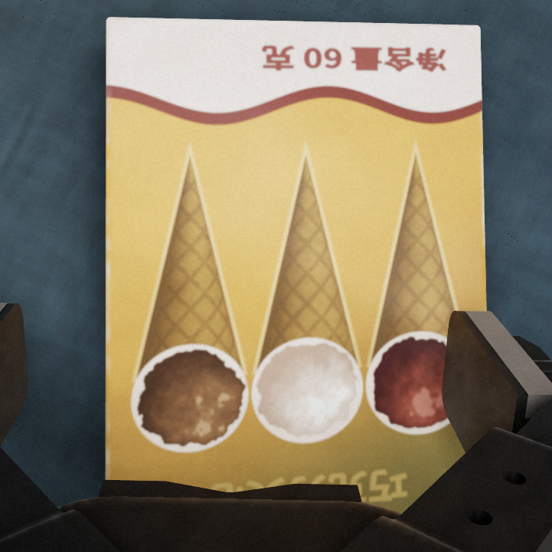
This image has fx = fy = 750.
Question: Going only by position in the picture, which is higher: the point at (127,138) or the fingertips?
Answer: the point at (127,138)

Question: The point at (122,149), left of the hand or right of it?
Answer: left

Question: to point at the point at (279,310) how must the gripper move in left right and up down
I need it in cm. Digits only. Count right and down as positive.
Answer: [+1.0, -0.2]

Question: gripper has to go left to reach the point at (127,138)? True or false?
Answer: true

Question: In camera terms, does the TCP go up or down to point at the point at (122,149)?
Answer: up

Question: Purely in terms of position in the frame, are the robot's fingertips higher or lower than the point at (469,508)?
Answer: higher

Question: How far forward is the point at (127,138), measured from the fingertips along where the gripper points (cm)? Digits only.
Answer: 1.8

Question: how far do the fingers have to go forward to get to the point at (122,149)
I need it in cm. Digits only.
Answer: 1.7

